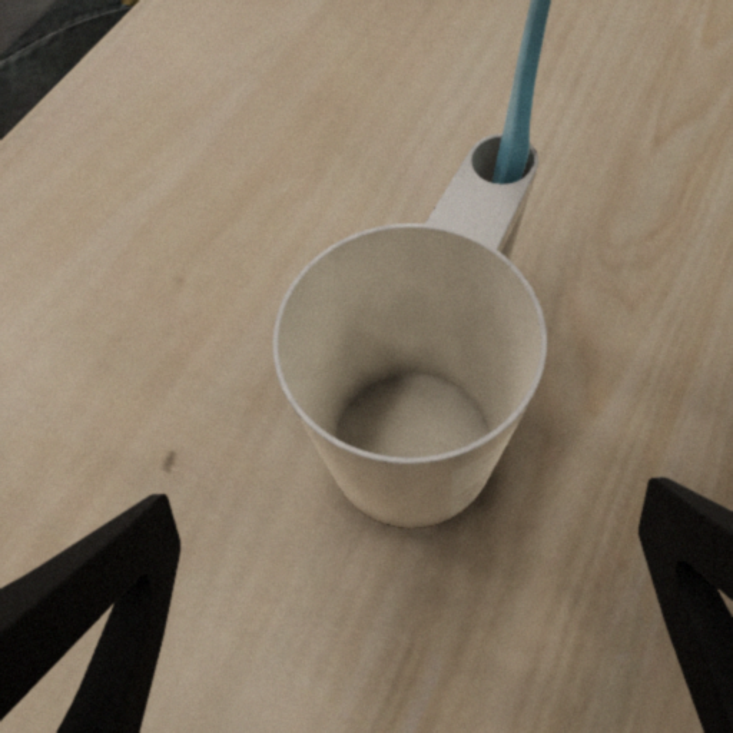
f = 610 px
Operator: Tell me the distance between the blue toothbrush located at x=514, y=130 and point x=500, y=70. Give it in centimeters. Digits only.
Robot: 20.1
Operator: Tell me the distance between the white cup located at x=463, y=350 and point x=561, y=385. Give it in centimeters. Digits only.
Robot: 5.7
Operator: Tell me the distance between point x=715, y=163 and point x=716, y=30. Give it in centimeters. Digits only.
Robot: 10.3
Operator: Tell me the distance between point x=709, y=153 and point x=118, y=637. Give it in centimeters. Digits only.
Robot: 33.7
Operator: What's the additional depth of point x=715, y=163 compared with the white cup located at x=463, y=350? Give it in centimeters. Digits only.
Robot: 7.6
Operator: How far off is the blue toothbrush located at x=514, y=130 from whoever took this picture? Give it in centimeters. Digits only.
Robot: 17.5
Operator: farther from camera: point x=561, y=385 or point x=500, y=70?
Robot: point x=500, y=70
